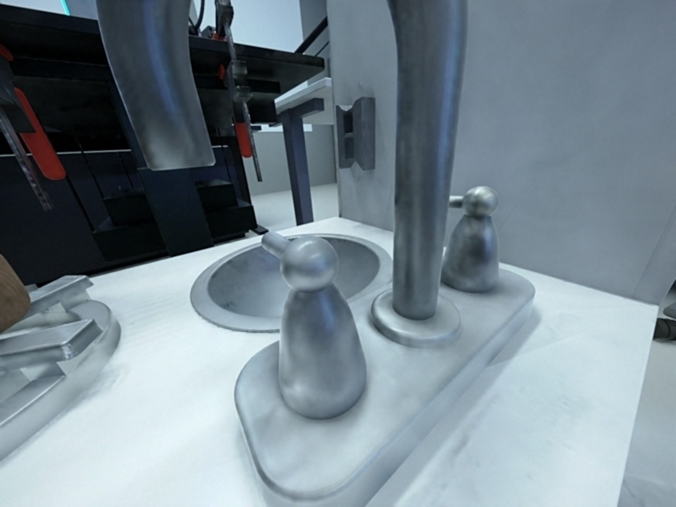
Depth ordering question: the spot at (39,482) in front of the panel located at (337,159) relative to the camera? yes
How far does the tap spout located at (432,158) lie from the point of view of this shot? 7.2 cm
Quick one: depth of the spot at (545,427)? 7.8 cm
